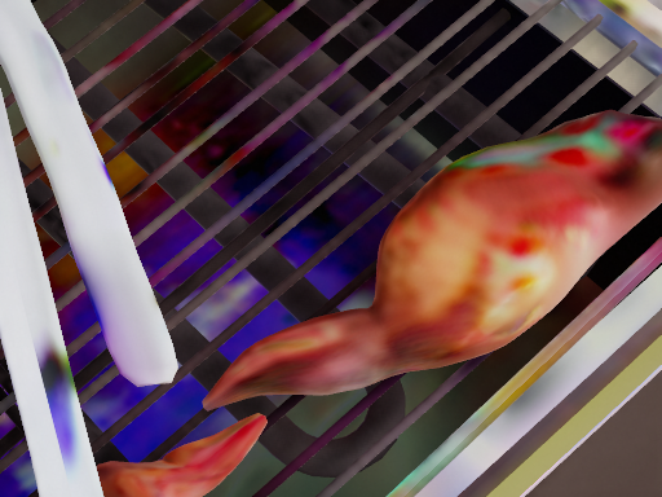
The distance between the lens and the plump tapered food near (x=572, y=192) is 52.8 centimetres.
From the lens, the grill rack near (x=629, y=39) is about 59.7 centimetres away.
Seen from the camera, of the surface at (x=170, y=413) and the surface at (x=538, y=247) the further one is the surface at (x=170, y=413).
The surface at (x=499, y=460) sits 51.4 centimetres from the camera.
